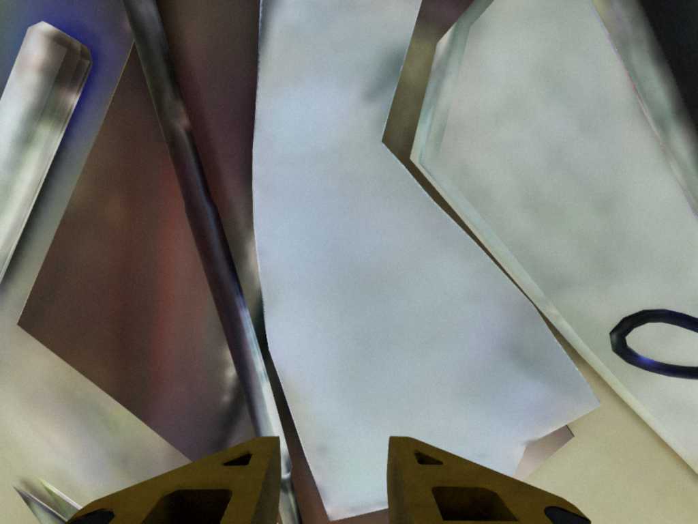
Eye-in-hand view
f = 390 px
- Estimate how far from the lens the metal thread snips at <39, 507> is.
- 137 mm
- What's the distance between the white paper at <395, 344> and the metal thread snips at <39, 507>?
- 141 mm
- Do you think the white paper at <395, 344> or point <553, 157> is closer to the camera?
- point <553, 157>
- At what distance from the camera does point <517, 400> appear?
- 117 mm
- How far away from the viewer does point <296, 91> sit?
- 92 mm
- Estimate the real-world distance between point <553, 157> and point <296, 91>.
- 64 mm
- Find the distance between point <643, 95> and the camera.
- 90 mm
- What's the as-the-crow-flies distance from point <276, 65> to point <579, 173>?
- 78 mm
